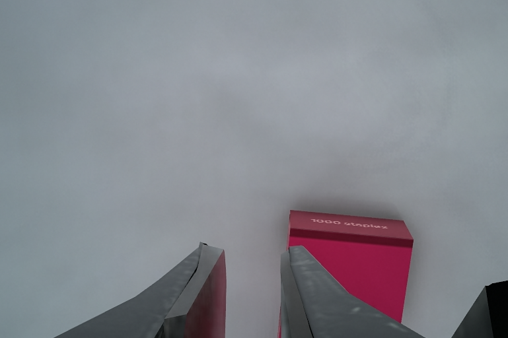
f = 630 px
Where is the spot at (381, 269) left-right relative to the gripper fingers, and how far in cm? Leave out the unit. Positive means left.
-3.7
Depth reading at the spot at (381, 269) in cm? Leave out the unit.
18.3
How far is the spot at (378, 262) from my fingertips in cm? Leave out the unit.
7.2
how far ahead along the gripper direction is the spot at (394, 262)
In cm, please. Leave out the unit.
3.4
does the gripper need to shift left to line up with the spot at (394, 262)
no
